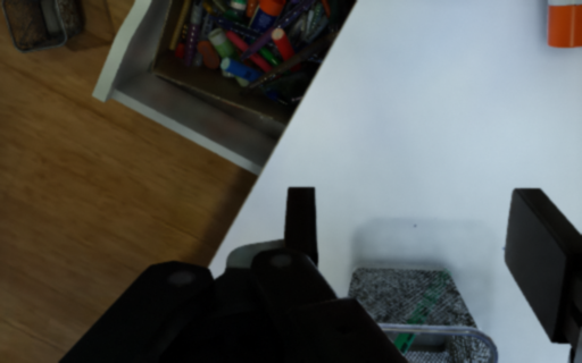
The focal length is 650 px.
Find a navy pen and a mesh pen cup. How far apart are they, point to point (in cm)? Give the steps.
Navy pen: pixel (248, 32), depth ≈ 75.6 cm
Mesh pen cup: pixel (56, 19), depth ≈ 119.9 cm
Offset across the image ≈ 40.2 cm
Depth offset = 119.9 - 75.6 = 44.3 cm
Straight-line distance = √(offset across the image² + depth offset²) = √(40.2² + 44.3²) = 59.8 cm
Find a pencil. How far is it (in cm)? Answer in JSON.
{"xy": [182, 19], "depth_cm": 76.1}
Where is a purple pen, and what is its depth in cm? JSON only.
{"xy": [288, 17], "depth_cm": 74.0}
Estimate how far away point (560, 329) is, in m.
0.137
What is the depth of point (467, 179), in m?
0.451
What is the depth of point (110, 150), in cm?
127.7
